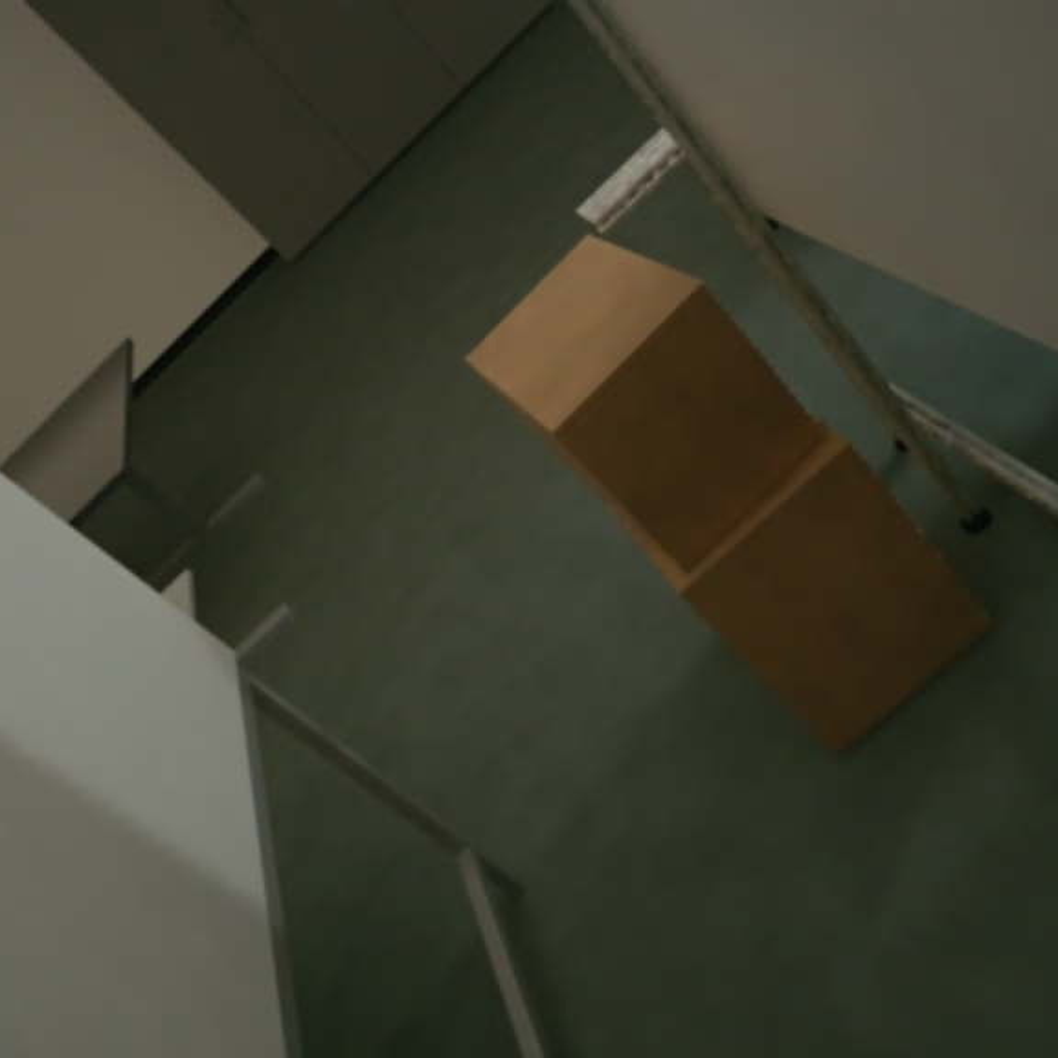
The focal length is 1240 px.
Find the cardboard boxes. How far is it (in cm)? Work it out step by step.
Position in the image: (855, 592)
Opposite edges: (544, 277), (919, 688)
Span in pixels = √((919 − 544)² + (688 − 277)²) = 556 px
Actual span ≈ 87.0 cm
Depth = focal length × actual span / span in pixels = 1240 × 87.0 / 556 = 194.0 cm
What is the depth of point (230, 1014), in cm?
123.3
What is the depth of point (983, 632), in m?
1.94
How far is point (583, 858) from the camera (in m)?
2.23
